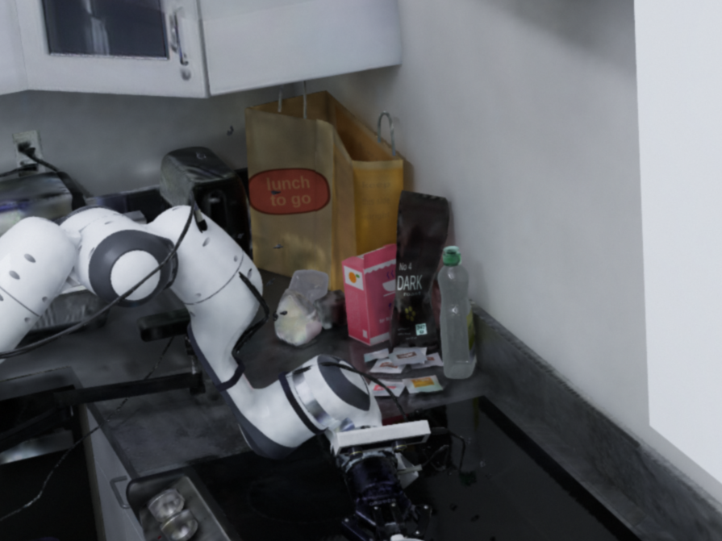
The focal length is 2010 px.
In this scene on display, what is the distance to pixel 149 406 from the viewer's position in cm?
342.3

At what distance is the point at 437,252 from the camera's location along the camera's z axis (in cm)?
349.8

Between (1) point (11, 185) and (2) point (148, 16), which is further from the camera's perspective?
(1) point (11, 185)

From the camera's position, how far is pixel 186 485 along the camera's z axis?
3.122 metres

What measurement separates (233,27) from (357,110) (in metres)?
0.480

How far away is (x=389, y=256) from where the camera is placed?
3.555 metres

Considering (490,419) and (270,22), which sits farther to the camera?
(270,22)

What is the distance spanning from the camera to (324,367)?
285.9cm

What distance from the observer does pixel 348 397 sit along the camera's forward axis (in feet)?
9.384

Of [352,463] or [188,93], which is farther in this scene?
[188,93]

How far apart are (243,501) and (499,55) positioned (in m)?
0.806

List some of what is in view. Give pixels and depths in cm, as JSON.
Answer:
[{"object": "dark brown pouch", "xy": [416, 327], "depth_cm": 351.6}, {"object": "stove knob", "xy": [180, 526], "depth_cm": 300.0}, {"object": "dish soap bottle", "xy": [461, 337], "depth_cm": 338.4}, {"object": "plastic bag", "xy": [303, 325], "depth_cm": 360.3}]

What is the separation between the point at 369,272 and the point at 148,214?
825mm

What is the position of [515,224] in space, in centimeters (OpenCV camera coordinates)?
(25.0, -7.4, 324.2)

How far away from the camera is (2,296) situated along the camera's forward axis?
2.600 meters

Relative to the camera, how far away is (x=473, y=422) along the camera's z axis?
3.246m

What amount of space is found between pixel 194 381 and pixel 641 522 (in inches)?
33.09

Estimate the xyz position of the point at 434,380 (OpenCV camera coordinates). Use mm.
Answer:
(125, 186, 3404)
